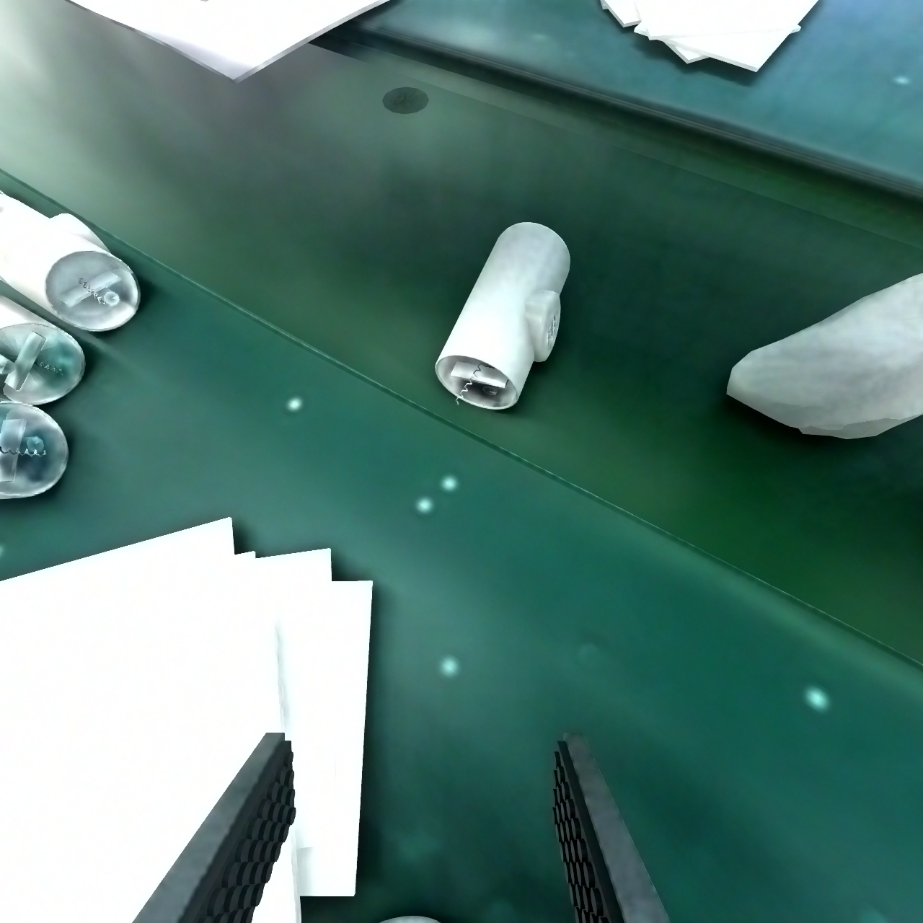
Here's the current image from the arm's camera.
| the tube @ <88, 296> L-R distance from jaws | 7.7 inches left |
| hand lateral shift for the spot at <481, 296> | 0.7 inches right |
| the packed white bag @ <859, 344> lateral side vs the fingertips | right |
| the spot at <7, 587> left or right of hand | left |
